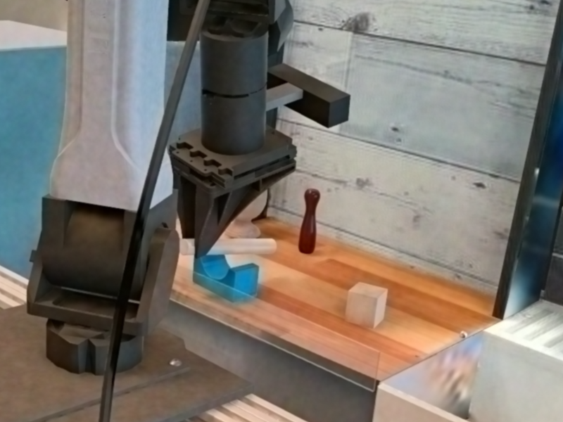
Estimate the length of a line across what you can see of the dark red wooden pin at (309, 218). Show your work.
Physical size ≈ 7.1 cm
Opposite edges: (306, 253), (312, 188)
Apparent size = √((312 − 306)² + (253 − 188)²) = 65 px
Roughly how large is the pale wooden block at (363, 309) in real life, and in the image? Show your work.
Physical size ≈ 3.9 cm
Opposite edges: (360, 325), (370, 284)
Apparent size = √((370 − 360)² + (325 − 284)²) = 42 px
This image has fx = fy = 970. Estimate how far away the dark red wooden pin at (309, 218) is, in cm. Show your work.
Distance = focal length × physical size / apparent size = 970 × 7.1 / 65 = 106.0 cm
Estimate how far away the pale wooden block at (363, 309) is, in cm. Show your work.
Distance = focal length × physical size / apparent size = 970 × 3.9 / 42 = 90.1 cm
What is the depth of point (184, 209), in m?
0.874
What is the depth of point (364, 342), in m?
0.847
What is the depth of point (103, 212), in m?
0.597
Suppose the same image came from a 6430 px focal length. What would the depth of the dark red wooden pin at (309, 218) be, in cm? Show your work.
Distance = focal length × physical size / apparent size = 6430 × 7.1 / 65 = 702.4 cm
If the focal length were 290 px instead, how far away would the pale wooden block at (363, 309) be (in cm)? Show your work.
Distance = focal length × physical size / apparent size = 290 × 3.9 / 42 = 26.9 cm
